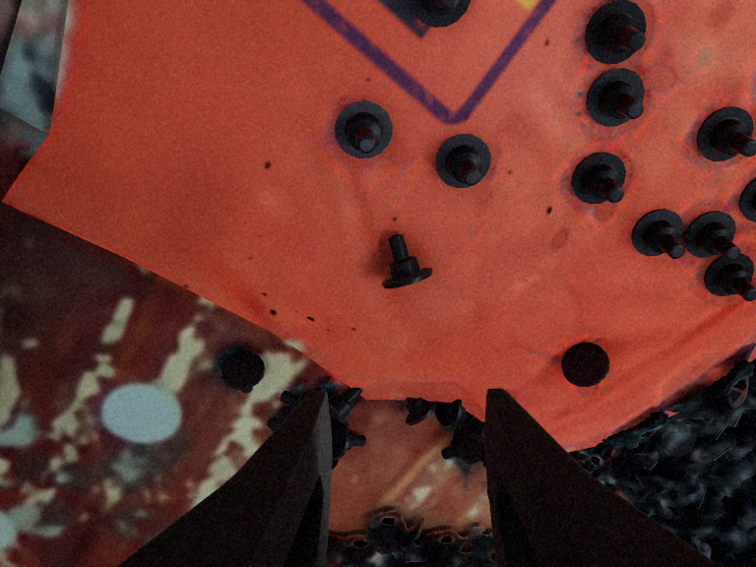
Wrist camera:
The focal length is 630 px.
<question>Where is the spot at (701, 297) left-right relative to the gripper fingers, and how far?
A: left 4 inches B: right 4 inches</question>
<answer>B</answer>
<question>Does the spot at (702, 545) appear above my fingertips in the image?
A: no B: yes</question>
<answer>A</answer>
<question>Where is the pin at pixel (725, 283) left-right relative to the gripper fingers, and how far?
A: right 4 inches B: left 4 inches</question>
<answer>A</answer>
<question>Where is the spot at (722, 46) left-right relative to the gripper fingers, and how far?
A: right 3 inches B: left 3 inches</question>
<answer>A</answer>
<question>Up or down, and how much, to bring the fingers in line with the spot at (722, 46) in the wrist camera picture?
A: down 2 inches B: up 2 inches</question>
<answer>B</answer>
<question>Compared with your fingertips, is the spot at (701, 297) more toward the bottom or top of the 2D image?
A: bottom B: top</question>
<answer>B</answer>
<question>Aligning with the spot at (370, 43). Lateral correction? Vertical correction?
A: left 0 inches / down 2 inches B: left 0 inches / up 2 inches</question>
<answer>B</answer>
